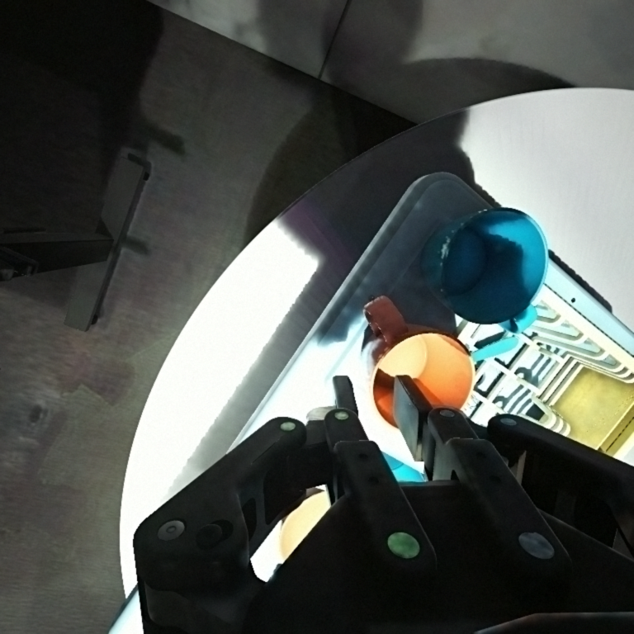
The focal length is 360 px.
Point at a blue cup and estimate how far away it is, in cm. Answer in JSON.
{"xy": [474, 274], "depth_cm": 22.0}
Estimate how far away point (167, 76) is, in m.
1.15
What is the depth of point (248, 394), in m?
0.33
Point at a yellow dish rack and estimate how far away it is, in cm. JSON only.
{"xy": [603, 413], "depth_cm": 27.6}
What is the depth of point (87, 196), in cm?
119.1
